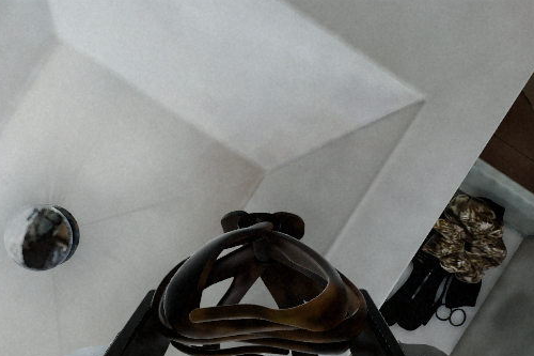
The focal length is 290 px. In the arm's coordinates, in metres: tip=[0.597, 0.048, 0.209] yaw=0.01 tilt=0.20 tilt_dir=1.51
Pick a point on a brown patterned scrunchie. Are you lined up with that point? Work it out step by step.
Brown patterned scrunchie: pixel (458, 244)
Spot straight below the gripper: (258, 239)
Gap right in the picture ≈ 0.285 m
Gap up in the picture ≈ -0.036 m
Picture right, in the arm's axes = (cos(yaw), sin(yaw)) = (cos(0.01), sin(0.01)) = (1.000, 0.010)
Picture up, in the arm's axes = (-sin(yaw), cos(yaw)) = (-0.010, 1.000)
Move = gap right × picture right + gap up × picture up = 0.285 × (1.000, 0.010) + (-0.036) × (-0.010, 1.000) = (0.285, -0.033) m
Goal = tip + move = (0.597, 0.048) + (0.285, -0.033) = (0.882, 0.015) m
Distance to move = √(0.285² + (-0.033)²) = 0.287 m
Lined up (within 0.02 m)? 0.287 ≥ 0.02, so no
